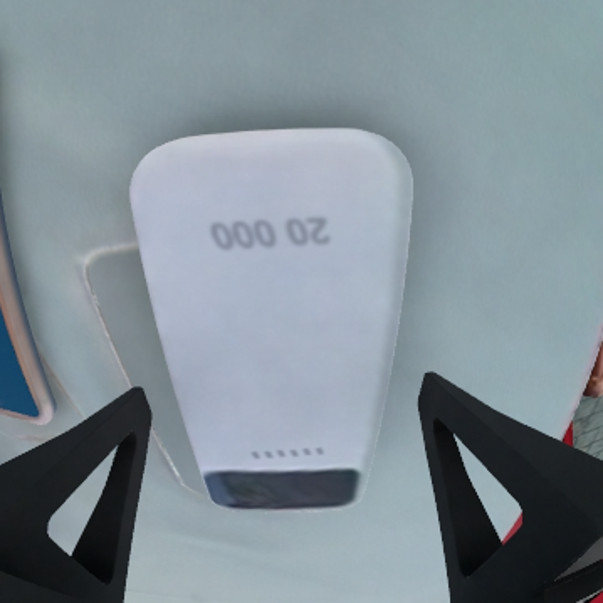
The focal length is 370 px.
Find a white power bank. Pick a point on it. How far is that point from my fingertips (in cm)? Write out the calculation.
Where the fingertips would meet: at (282, 398), depth ≈ 11.3 cm
White power bank: at (299, 378), depth ≈ 10.8 cm
Ahead = object depth - fingertip depth = 10.8 - 11.3 = -0.5 cm
Right of the fingertips ≈ 0.5 cm
Down from the fingertips ≈ -0.7 cm
Total distance = sqrt(ahead^2 + right^2 + down^2) = sqrt((-0.5)^2 + 0.5^2 + (-0.7)^2) = 1.0 cm
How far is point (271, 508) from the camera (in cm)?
14.7
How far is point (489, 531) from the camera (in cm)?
7.6
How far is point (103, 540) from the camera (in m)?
0.08
